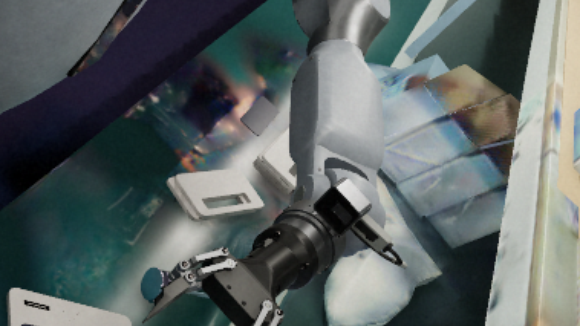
Measure how far the surface at column 476, row 184 and the surface at column 25, row 9 are from each other.
Approx. 135.3 centimeters.
The surface at column 579, row 124 is how far from the camera?
Approx. 89.1 centimeters.
which one is more distant the surface at column 231, row 46 or the surface at column 314, row 303
The surface at column 231, row 46.
